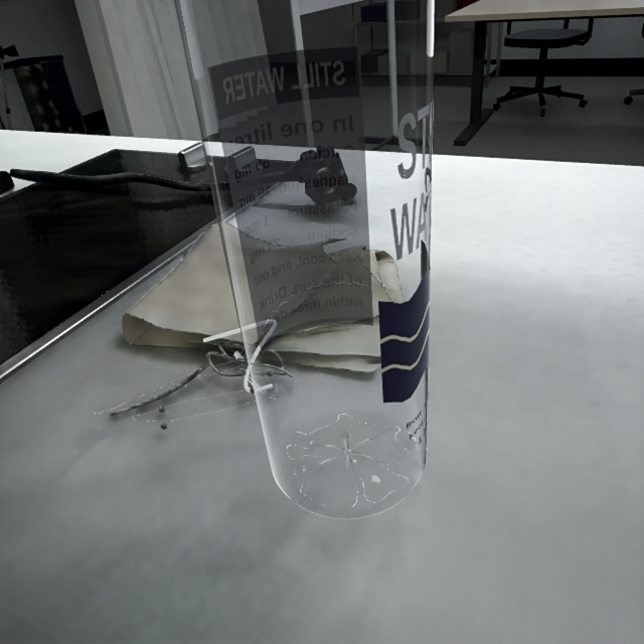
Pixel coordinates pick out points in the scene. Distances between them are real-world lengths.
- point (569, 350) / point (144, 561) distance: 25.3 centimetres
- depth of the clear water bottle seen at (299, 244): 16.5 centimetres
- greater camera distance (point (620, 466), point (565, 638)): point (620, 466)
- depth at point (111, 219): 55.4 centimetres
